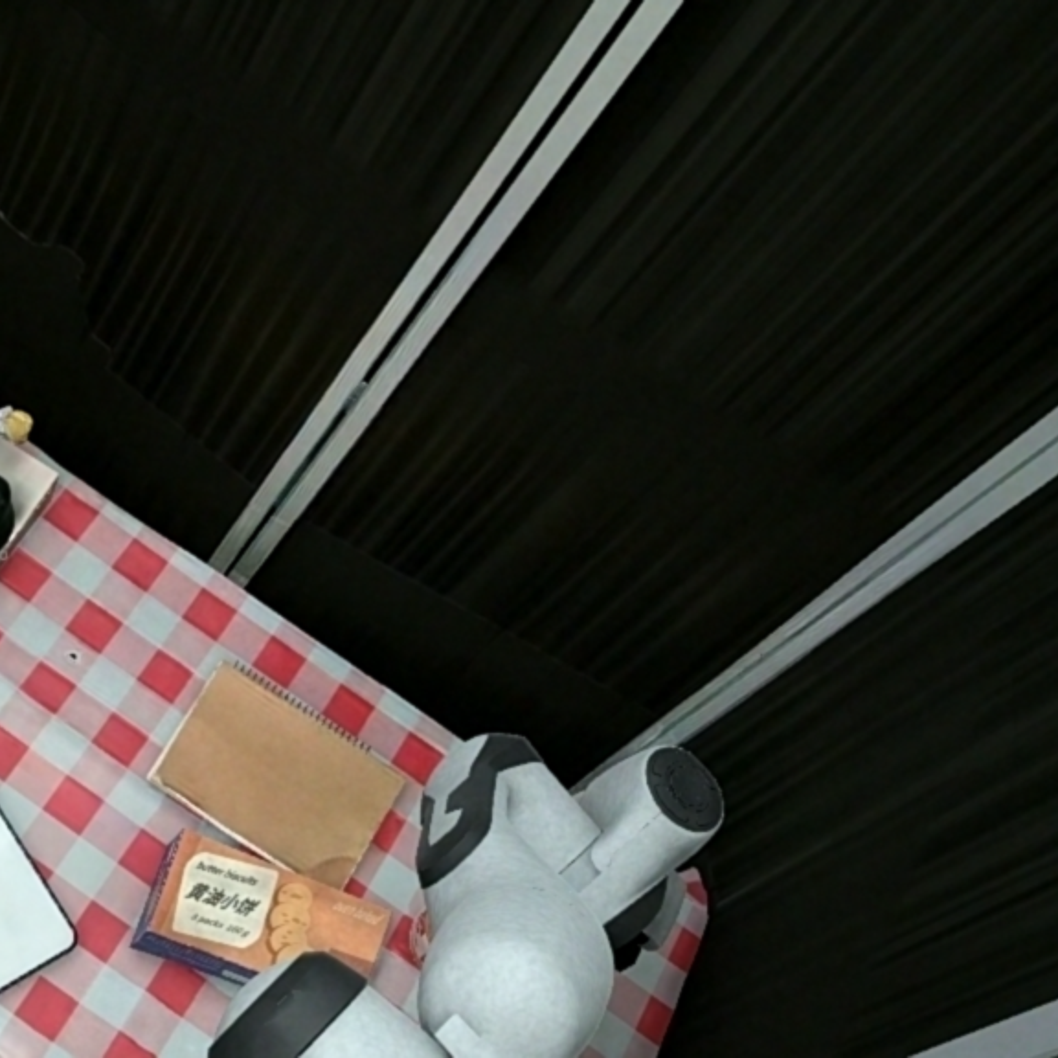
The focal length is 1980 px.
Width of the brown spiral notebook at [335, 796] please. Answer: It's about 0.21 m across.
Estimate the camera's range to the brown spiral notebook at [335, 796]. Answer: Approximately 1.85 m.
